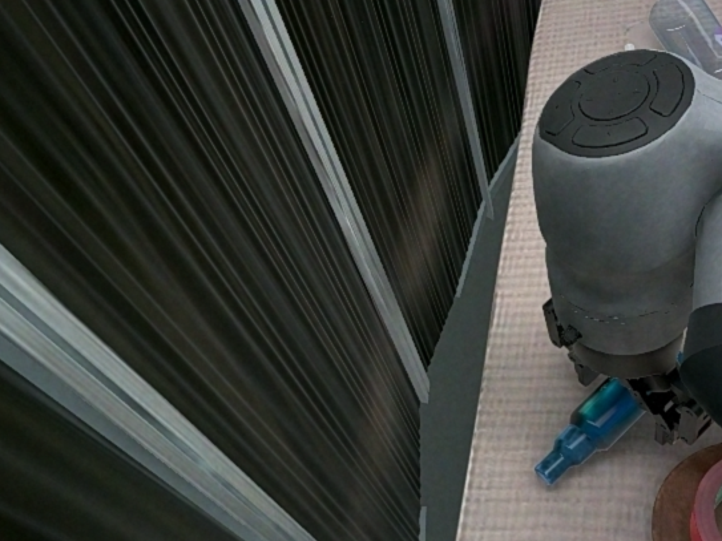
1. Please tell me the depth of the spot at 478,231 as seen from the camera.
~164.5 cm
2. Please tell me the depth of the spot at 701,344 as seen from the camera.
~32.7 cm
3. Please tell me the depth of the spot at 644,358 as seen from the camera.
~48.1 cm
4. Please tell me the depth of the spot at 690,521 as seen from the camera.
~56.0 cm
